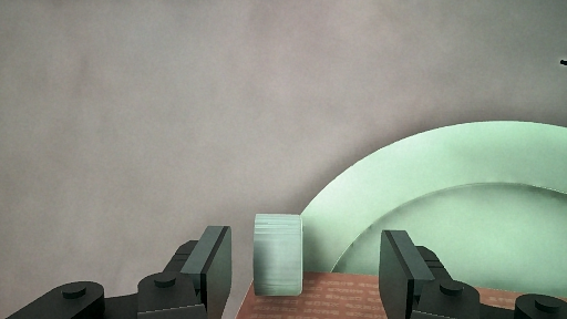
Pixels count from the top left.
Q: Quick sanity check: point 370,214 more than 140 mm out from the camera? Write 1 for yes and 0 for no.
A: 1
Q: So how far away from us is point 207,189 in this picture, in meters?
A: Approximately 0.212 m.
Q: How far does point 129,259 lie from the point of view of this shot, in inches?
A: Approximately 8.9 in.
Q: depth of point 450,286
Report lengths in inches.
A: Approximately 4.3 in.
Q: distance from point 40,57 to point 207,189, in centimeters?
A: Approximately 9.3 cm.
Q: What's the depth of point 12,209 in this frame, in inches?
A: Approximately 9.2 in.
